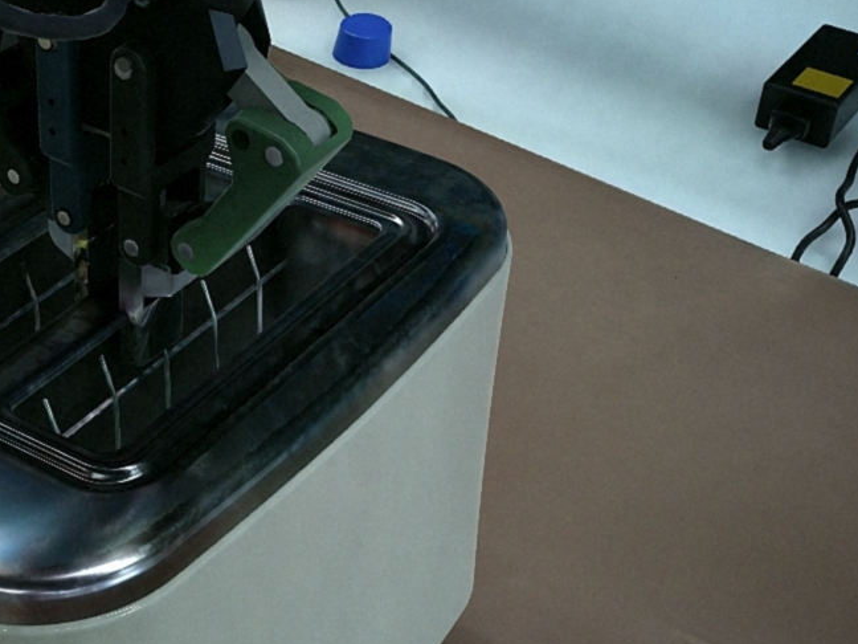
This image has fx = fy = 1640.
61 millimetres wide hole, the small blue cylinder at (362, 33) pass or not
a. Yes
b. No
a.
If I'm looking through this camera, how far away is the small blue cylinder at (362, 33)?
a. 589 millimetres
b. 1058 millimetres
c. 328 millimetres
b.
